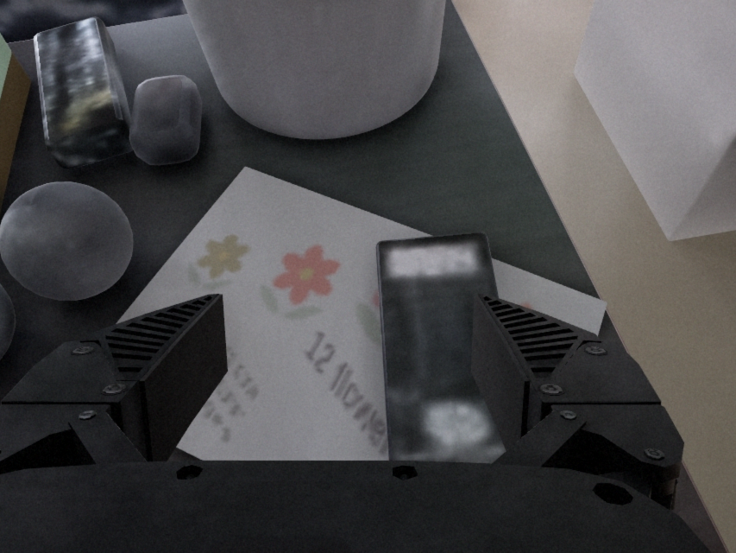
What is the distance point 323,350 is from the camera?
0.26 m

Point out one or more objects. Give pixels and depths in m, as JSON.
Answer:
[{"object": "glossy rectangular block", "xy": [90, 126], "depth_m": 0.328}, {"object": "small grey rounded block", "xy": [175, 102], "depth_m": 0.335}, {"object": "grey ball", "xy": [72, 238], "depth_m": 0.252}]

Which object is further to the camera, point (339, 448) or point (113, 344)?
point (339, 448)

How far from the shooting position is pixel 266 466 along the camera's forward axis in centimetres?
6.6

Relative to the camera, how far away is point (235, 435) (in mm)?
245

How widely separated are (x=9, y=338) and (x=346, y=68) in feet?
0.68

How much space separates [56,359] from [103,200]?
153 millimetres

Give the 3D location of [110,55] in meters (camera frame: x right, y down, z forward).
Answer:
(-0.164, -0.140, 0.366)

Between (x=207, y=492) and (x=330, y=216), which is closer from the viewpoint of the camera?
(x=207, y=492)

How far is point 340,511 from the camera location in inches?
2.28

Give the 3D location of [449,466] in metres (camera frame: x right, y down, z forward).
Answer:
(0.009, 0.022, 0.066)

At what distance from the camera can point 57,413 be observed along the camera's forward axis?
0.361ft

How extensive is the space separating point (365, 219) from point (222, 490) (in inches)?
9.79

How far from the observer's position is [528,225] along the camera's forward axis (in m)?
0.30

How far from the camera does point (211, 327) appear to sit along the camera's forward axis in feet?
0.57

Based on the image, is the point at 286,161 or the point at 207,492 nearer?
the point at 207,492

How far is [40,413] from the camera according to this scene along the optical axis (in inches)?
4.33

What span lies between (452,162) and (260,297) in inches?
5.39
